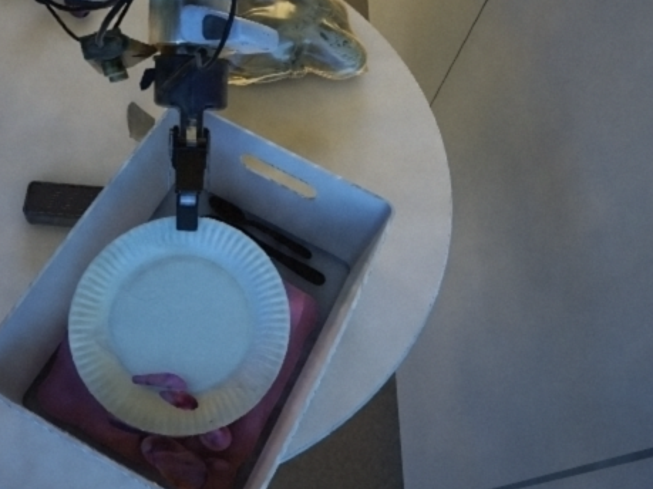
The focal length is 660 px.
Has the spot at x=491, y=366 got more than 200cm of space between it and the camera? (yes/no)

no

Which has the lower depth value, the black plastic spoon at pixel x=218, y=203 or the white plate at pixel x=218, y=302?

white plate

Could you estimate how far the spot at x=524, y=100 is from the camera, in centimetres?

128.7

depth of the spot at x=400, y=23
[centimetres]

216.5

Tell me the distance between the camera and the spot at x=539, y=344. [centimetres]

117.9

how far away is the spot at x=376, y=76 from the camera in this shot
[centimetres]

105.3

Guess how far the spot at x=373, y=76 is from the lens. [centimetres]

105.2

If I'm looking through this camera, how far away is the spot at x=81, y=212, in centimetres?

82.0

